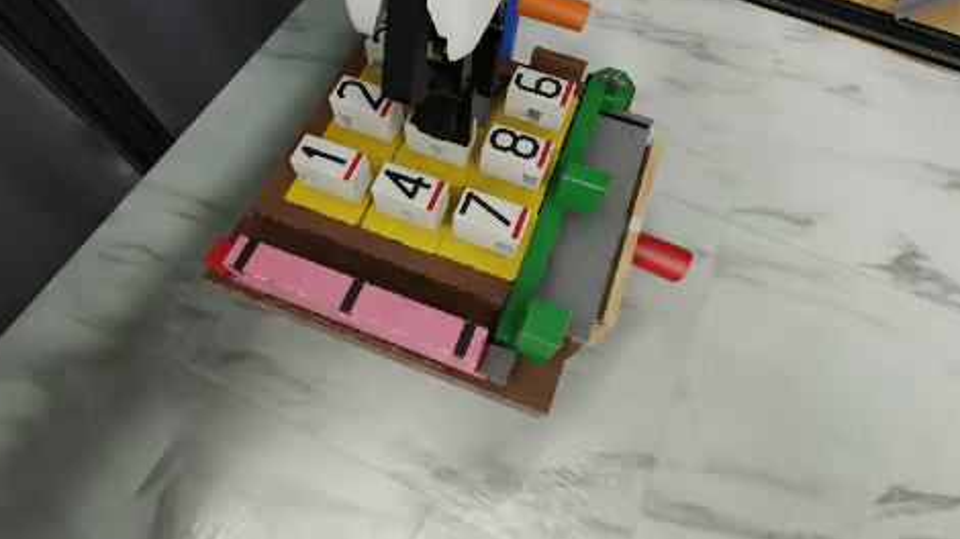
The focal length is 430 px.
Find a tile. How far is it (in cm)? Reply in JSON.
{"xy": [489, 225], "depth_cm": 23.0}
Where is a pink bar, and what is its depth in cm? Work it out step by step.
Location: (342, 305)
Opposite edges: (229, 253), (485, 353)
Span in pixels = √((485 - 229)² + (353 - 253)²) = 275 px
Physical span ≈ 13.9 cm
Distance = focal length · physical span / span in pixels = 430 · 13.9 / 275 = 21.7 cm
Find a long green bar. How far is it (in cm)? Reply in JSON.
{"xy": [566, 188], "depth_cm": 24.5}
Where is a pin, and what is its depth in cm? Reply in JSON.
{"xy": [572, 11], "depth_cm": 25.8}
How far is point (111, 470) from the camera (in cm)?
29.0
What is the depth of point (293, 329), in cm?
32.8
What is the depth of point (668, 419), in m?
0.312
